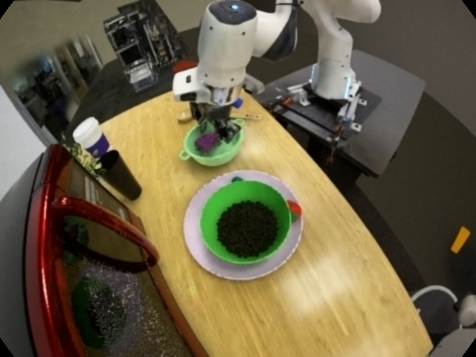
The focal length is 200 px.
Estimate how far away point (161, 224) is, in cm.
42.8
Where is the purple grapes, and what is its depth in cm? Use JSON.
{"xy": [204, 142], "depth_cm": 51.0}
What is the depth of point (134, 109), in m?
0.787
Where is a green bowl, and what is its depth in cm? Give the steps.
Location: (213, 207)
Edge pixels: (200, 221), (290, 221)
Size in pixels = 290 - 200 = 90 px
True size ~ 16.0 cm
Distance from the camera = focal length * true size / size in pixels = 200 * 16.0 / 90 = 35.6 cm
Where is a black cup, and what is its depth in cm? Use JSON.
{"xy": [123, 180], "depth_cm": 41.4}
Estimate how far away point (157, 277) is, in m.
0.293
